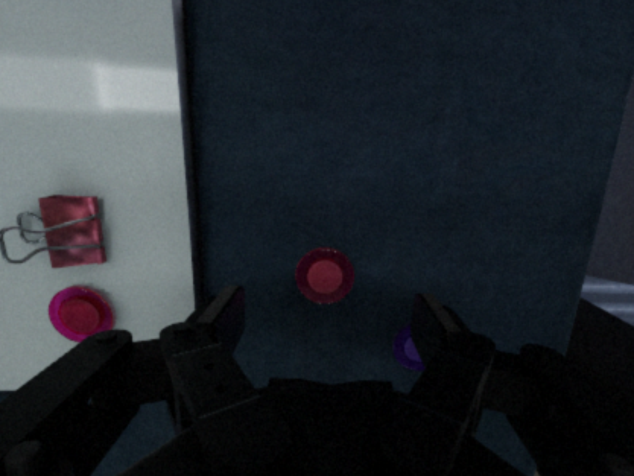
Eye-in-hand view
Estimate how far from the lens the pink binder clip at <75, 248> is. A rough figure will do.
Looks like 17 centimeters.

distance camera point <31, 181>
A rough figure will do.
Its depth is about 17 centimeters.

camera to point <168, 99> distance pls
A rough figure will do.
16 centimeters, roughly.

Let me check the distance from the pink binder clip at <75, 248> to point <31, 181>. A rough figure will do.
It's about 4 centimeters.

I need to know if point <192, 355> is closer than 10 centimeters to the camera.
Yes

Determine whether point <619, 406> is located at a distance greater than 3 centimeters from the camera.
Yes

